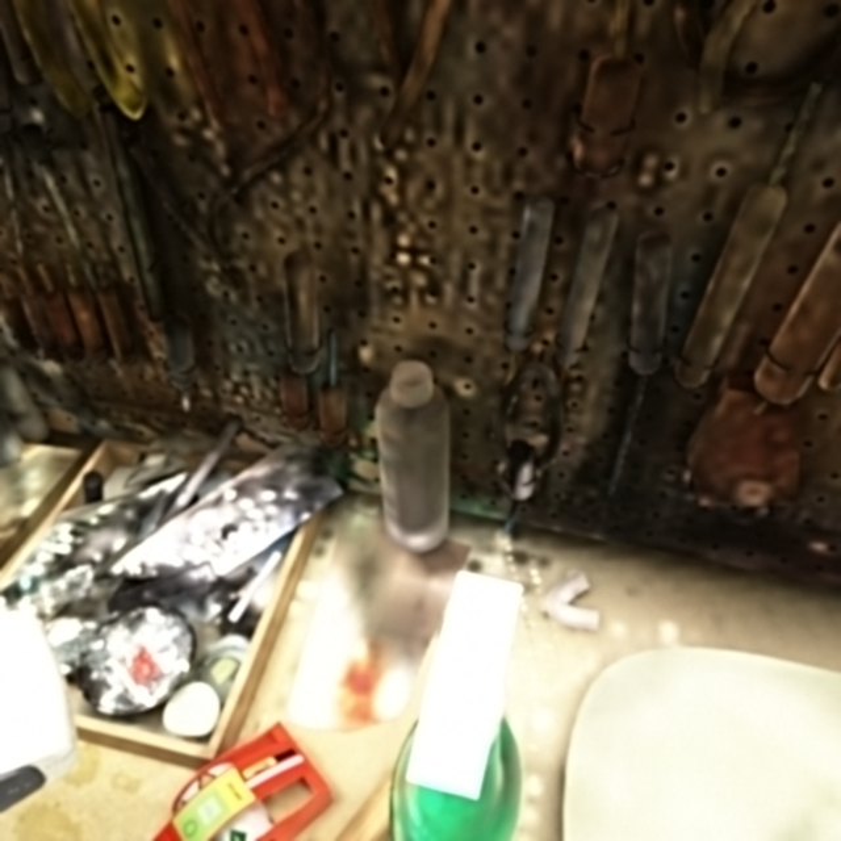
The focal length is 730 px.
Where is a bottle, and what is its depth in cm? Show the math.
Location: (422, 493)
Opposite edges: (381, 467), (448, 467)
Size in the image = 448 - 381 = 67 px
True size ≈ 5.0 cm
Depth = focal length * true size / size in the image = 730 * 5.0 / 67 = 54.5 cm
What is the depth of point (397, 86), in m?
0.363
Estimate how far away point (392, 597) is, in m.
0.570
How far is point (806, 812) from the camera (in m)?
0.392
